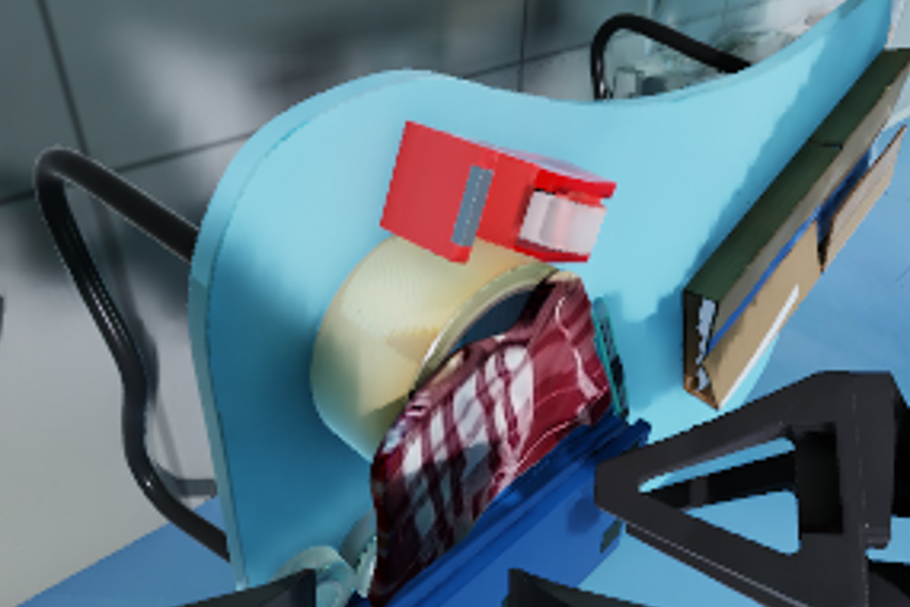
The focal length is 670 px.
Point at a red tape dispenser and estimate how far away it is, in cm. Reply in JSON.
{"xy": [528, 215], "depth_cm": 23.7}
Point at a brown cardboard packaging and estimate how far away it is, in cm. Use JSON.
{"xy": [764, 241], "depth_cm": 45.2}
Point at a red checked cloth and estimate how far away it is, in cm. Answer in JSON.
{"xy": [461, 458], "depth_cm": 21.9}
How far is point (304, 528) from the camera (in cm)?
27.6
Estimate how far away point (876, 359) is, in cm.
81.3
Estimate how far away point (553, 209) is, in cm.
23.3
